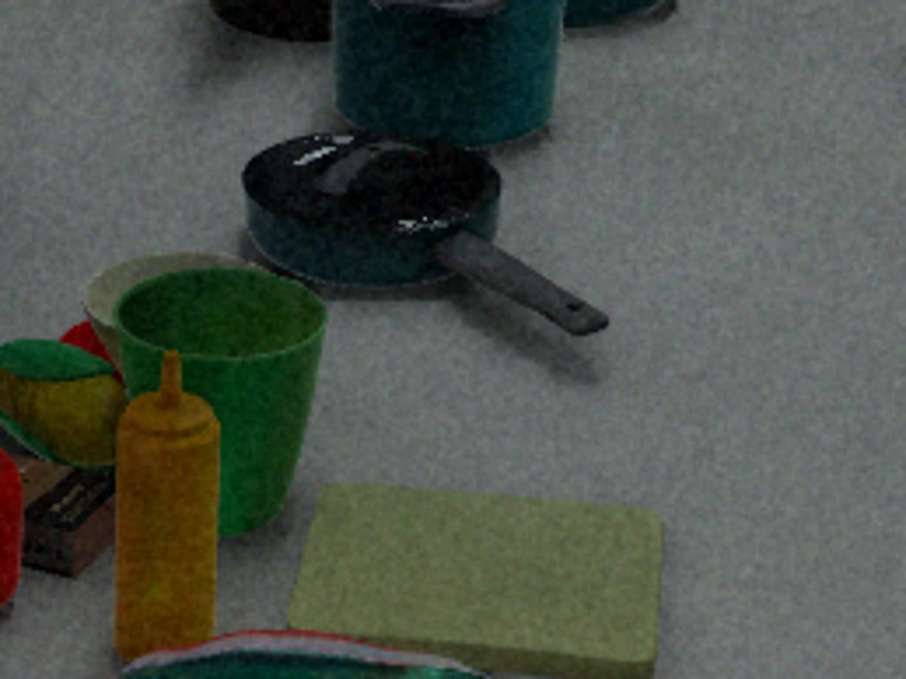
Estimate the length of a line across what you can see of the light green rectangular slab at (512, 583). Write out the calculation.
True size ≈ 12.6 cm
Edges: (301, 563), (660, 598)
Size in pixels = sqrt((660 - 301)^2 + (598 - 563)^2) = 361 px
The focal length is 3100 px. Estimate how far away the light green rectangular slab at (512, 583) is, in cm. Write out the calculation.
Depth = focal length * true size / size in pixels = 3100 * 12.6 / 361 = 108.2 cm
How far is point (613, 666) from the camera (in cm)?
104.8
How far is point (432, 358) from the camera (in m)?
1.274
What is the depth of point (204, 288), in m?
1.167
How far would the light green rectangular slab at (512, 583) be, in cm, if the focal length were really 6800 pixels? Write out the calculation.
Depth = focal length * true size / size in pixels = 6800 * 12.6 / 361 = 237.3 cm
